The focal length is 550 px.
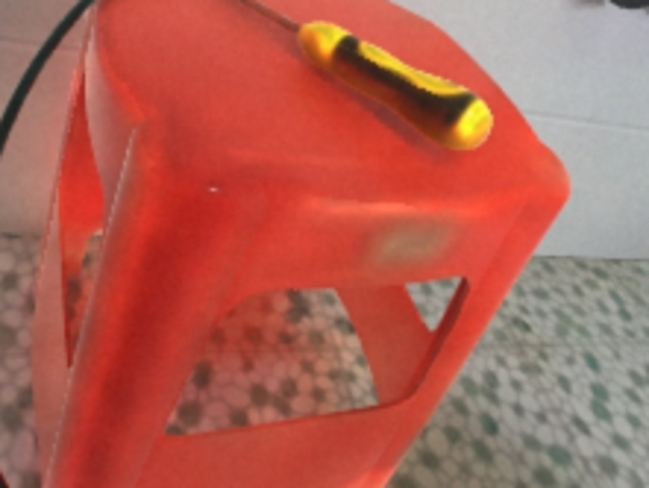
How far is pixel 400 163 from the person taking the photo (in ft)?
0.954

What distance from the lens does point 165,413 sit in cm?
32.4

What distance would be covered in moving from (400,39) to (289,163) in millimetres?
198

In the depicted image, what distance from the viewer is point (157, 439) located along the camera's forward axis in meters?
0.342

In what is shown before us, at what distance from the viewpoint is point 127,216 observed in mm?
240

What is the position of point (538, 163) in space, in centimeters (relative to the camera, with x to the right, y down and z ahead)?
(11.7, -4.9, 34.7)

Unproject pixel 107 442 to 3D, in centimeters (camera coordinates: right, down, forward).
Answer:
(-13.9, 12.1, 32.5)

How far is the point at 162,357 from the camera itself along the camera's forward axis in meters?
0.282

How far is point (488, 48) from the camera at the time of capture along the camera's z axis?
0.673 meters

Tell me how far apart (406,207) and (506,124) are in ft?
0.444

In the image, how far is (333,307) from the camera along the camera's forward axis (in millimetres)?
799

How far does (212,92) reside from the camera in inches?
10.65
